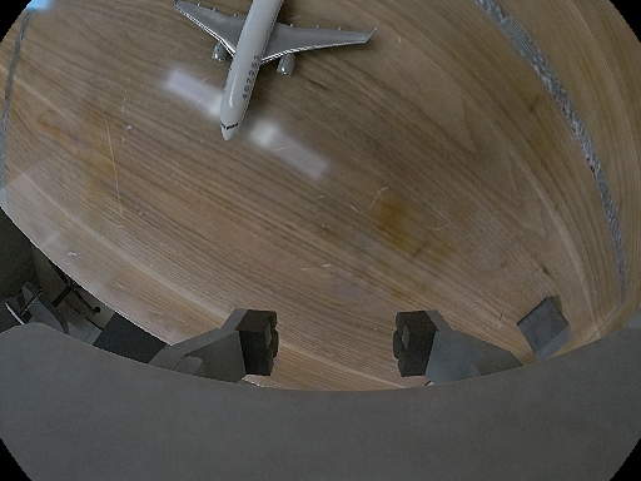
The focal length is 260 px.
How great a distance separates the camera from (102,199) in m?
0.18

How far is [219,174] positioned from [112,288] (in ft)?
0.70

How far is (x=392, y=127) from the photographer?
153 millimetres

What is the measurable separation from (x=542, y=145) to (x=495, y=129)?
2.20 inches

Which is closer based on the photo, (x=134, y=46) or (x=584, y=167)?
(x=134, y=46)

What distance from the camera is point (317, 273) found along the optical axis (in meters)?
0.21

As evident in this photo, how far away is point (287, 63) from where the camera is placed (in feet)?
0.41

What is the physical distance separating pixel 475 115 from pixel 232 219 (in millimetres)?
194

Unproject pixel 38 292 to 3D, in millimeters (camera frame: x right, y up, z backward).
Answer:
(-1728, -318, -879)

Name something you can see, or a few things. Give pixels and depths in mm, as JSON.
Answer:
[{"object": "toy airplane", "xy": [272, 39], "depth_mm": 116}, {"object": "dark gray cube", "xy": [536, 325], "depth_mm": 225}]

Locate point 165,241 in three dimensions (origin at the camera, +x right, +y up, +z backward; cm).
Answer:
(-13.5, -0.1, -20.0)

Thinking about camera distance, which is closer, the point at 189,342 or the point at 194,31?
the point at 189,342

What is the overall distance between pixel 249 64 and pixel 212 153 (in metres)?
0.07

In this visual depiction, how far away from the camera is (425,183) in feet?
0.56

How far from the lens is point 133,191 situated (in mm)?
176

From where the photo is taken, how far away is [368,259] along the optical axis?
0.673 ft

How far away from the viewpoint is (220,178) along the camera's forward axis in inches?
6.80

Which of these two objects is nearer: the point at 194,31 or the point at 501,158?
the point at 194,31
